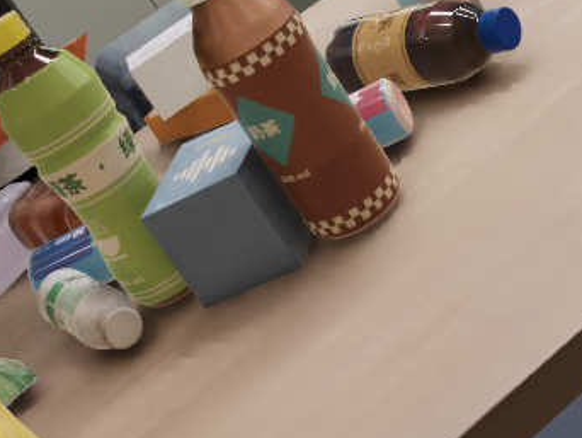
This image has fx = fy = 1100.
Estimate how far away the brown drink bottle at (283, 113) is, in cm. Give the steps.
Real size ≈ 6.1 cm
Edges: (248, 137), (336, 77)
Size in pixels = √((336 - 248)² + (137 - 77)²) = 107 px
Depth = focal length · real size / size in pixels = 1100 · 6.1 / 107 = 62.7 cm
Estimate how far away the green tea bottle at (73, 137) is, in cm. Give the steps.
Real size ≈ 18.6 cm
Edges: (13, 46), (178, 298)
Size in pixels = √((178 - 13)² + (298 - 46)²) = 301 px
Depth = focal length · real size / size in pixels = 1100 · 18.6 / 301 = 68.0 cm
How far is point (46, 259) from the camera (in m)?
0.778
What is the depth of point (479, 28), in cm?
71.5
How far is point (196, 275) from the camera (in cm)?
66.1
